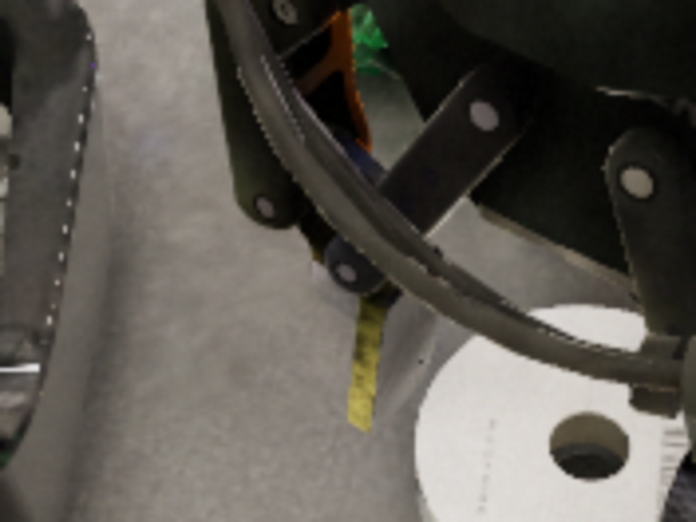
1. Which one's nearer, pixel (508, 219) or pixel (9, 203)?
pixel (508, 219)
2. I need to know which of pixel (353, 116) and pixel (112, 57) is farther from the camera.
pixel (112, 57)
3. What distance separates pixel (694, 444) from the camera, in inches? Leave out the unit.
9.6
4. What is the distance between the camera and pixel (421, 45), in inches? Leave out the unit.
9.1
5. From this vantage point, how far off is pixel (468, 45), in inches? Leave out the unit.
8.9
